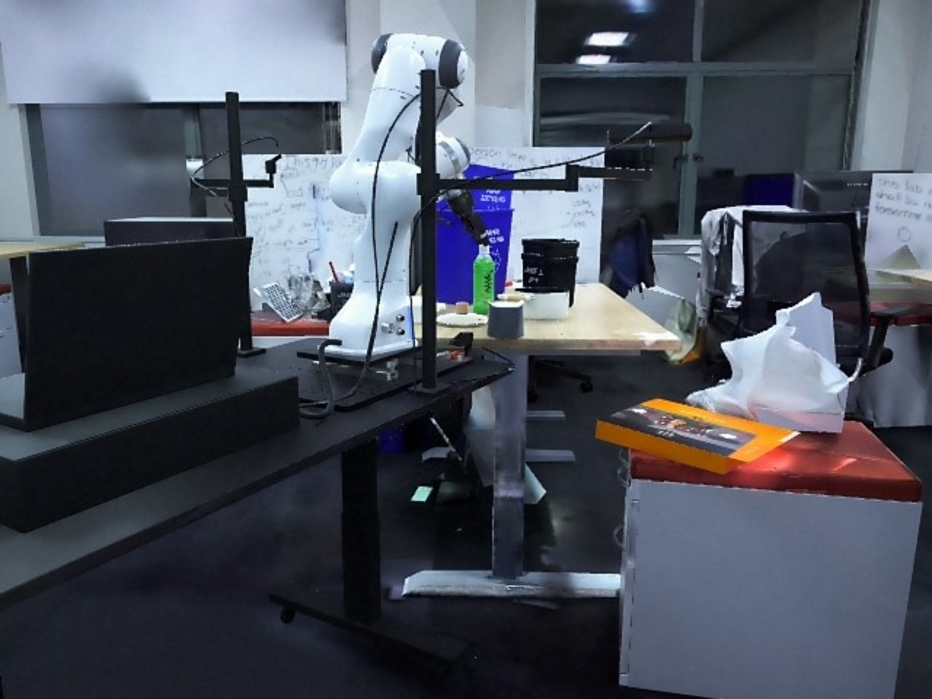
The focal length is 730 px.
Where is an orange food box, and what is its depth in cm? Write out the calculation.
Position in the image: (653, 428)
Edge pixels: (607, 416), (764, 454)
Size in pixels = sqrt((764 - 607)**2 + (454 - 416)**2) = 162 px
Real size ~ 35.0 cm
Distance = focal length * real size / size in pixels = 730 * 35.0 / 162 = 157.7 cm
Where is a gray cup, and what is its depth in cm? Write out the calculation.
Position in the image: (511, 325)
Edge pixels: (488, 321), (523, 321)
Size in pixels = 523 - 488 = 35 px
Real size ~ 9.0 cm
Distance = focal length * real size / size in pixels = 730 * 9.0 / 35 = 187.7 cm
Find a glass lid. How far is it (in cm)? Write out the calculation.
Position in the image: (457, 321)
Edge pixels: (441, 314), (483, 314)
Size in pixels = 483 - 441 = 42 px
Real size ~ 11.7 cm
Distance = focal length * real size / size in pixels = 730 * 11.7 / 42 = 203.4 cm
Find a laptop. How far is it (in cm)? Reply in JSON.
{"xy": [140, 348], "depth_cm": 101.3}
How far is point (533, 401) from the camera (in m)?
3.906
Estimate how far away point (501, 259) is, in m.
2.442
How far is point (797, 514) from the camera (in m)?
1.494
